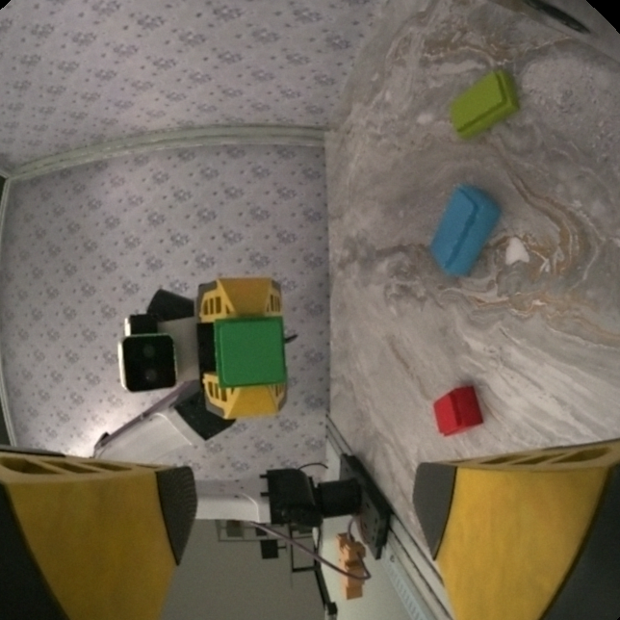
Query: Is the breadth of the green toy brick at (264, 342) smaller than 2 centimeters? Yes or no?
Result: no
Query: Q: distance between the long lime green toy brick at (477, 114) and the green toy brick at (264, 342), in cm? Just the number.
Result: 20.8
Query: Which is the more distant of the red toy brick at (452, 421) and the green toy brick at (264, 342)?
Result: red toy brick
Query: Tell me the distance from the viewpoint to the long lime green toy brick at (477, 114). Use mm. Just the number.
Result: 145
